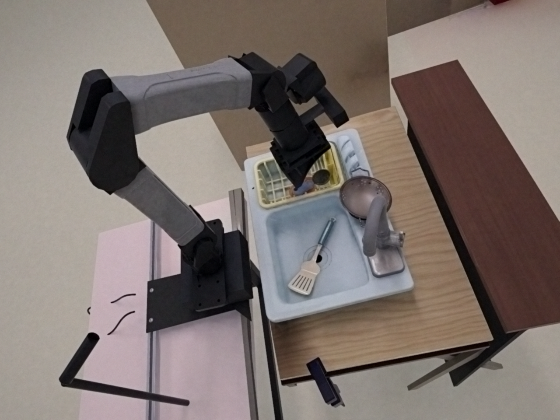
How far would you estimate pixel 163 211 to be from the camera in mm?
619

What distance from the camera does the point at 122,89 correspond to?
0.467 metres

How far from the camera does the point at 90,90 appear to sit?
472mm

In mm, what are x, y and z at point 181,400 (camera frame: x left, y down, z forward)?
(194, 377, 765)

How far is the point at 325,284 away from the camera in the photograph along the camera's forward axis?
2.543 feet

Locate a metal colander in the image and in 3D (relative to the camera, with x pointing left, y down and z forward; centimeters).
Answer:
(355, 194), at (-15.1, -3.2, 77.9)

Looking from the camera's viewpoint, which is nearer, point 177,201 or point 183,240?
point 177,201

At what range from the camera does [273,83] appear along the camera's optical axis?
57.4cm

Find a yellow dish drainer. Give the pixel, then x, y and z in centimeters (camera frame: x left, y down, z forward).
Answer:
(334, 176), at (-11.9, -7.3, 85.2)

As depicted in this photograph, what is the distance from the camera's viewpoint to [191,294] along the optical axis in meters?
0.813

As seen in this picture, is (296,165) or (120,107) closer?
(120,107)

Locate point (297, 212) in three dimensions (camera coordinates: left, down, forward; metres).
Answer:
(-0.038, 0.006, 0.836)

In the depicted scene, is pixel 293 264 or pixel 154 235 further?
pixel 154 235

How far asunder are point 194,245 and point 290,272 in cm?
21.4

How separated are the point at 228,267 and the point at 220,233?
0.255 feet

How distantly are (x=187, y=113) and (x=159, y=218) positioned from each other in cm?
18.5

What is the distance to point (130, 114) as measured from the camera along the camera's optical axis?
1.496ft

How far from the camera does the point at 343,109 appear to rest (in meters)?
0.657

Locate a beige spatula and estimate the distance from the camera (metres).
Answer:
(311, 271), 0.793 metres

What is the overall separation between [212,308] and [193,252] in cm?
13.3
